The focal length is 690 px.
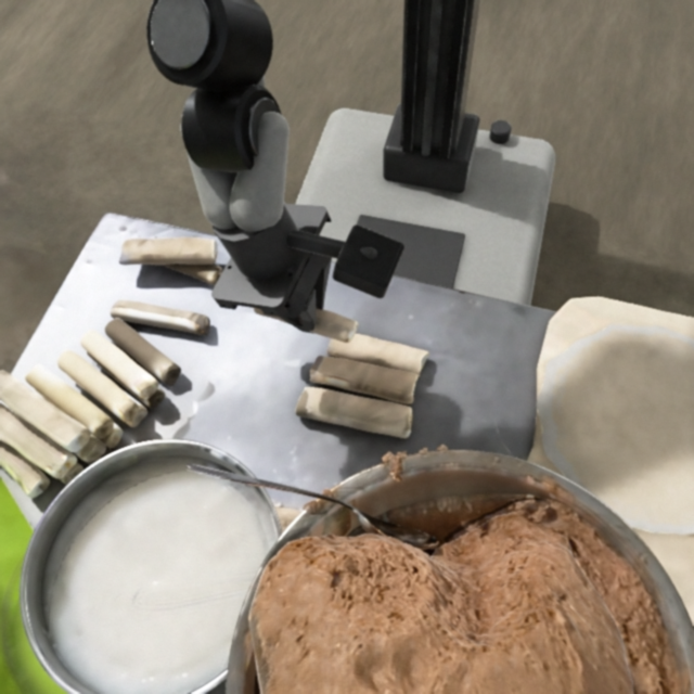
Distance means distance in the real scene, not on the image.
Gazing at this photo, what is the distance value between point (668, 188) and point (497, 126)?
482 mm

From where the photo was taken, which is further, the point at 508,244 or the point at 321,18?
the point at 321,18

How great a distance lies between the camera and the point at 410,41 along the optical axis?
1.048m

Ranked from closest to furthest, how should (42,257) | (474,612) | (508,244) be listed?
(474,612), (508,244), (42,257)

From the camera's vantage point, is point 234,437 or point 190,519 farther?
point 234,437

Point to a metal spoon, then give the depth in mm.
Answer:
(385, 529), 509 mm

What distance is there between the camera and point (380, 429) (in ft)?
2.041

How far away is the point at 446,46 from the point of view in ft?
3.462

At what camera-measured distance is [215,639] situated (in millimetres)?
510

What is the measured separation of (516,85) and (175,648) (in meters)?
1.600

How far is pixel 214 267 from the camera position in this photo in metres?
0.715

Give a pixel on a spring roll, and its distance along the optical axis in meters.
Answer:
(332, 324), 0.606 meters

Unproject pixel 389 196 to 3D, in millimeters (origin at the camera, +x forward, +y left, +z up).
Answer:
(1316, -81, 285)

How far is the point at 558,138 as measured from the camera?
5.385 ft

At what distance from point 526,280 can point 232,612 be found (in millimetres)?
870

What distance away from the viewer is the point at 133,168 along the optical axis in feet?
5.431

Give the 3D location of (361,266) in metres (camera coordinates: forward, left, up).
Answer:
(0.498, -0.010, 0.058)

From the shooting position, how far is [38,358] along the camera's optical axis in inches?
27.27

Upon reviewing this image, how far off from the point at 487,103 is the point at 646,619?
1478mm
